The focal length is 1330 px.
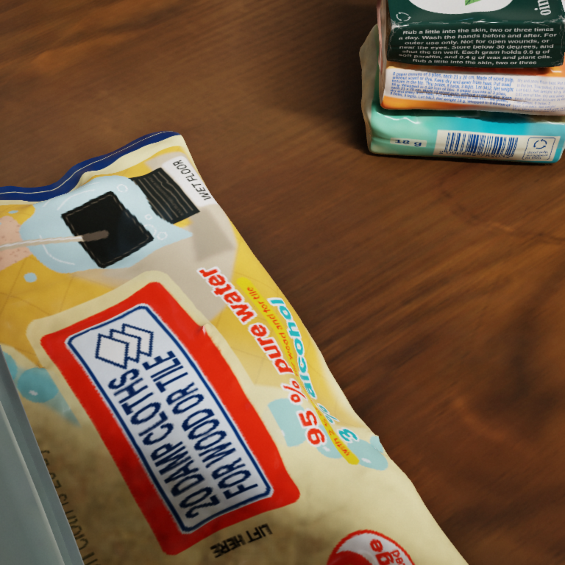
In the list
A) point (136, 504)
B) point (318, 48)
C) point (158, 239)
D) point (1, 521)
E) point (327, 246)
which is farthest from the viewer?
point (318, 48)

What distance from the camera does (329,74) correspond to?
51.9 cm

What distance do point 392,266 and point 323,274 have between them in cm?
2.4

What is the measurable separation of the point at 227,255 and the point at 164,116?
0.108m

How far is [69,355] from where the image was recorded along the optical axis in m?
0.383

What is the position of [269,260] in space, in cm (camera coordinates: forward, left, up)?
(45.8, 0.4, 0.8)

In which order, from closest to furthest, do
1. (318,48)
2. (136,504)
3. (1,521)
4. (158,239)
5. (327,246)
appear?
1. (1,521)
2. (136,504)
3. (158,239)
4. (327,246)
5. (318,48)

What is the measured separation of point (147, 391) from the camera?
0.375 meters

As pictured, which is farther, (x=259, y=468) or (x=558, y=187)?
(x=558, y=187)

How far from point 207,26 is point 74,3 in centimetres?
5.6

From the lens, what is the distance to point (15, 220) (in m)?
0.405

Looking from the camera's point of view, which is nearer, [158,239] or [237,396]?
[237,396]

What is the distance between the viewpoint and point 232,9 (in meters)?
0.541

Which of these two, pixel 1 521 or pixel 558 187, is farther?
pixel 558 187

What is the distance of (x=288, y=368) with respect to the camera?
38.6cm

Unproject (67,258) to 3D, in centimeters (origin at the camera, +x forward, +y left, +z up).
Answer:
(40.3, 6.5, 0.7)

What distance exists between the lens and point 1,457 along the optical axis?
0.082 metres

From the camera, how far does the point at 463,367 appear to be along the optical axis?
0.434 meters

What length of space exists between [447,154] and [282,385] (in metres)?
0.144

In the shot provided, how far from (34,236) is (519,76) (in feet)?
0.571

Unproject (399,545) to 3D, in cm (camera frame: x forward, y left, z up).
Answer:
(35.9, -3.2, -7.1)

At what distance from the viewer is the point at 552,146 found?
482 millimetres
